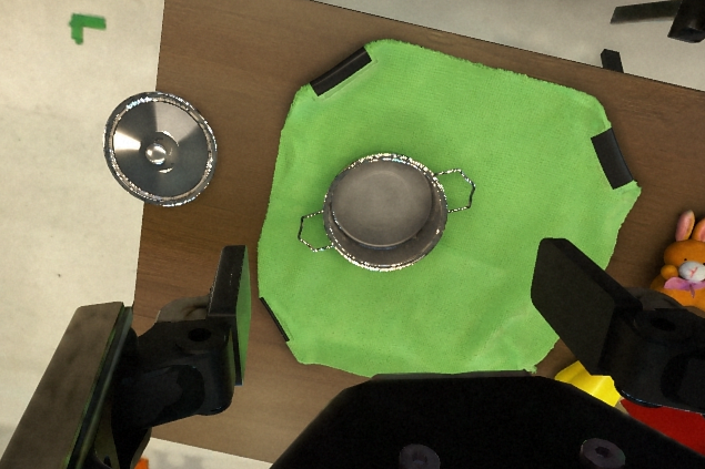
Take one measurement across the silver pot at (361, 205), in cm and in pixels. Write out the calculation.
Actual size ≈ 9.9 cm
Edges: (370, 269), (401, 153)
Size in the image = sqrt((401 - 370)^2 + (269 - 153)^2) = 120 px
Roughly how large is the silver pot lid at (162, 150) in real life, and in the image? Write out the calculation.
Actual size ≈ 9.7 cm
Edges: (117, 105), (203, 191)
Size in the image = sqrt((203 - 117)^2 + (191 - 105)^2) = 122 px
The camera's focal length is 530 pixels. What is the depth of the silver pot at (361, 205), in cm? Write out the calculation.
Depth = focal length * actual size / size in the image = 530 * 9.9 / 120 = 43.7 cm
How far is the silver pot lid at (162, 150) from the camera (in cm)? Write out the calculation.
Depth = focal length * actual size / size in the image = 530 * 9.7 / 122 = 42.1 cm
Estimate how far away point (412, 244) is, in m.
0.454
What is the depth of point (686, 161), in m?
0.425
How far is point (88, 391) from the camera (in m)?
0.085
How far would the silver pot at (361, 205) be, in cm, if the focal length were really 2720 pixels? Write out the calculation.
Depth = focal length * actual size / size in the image = 2720 * 9.9 / 120 = 224.4 cm
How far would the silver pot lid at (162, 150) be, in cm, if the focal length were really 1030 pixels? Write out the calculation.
Depth = focal length * actual size / size in the image = 1030 * 9.7 / 122 = 81.9 cm
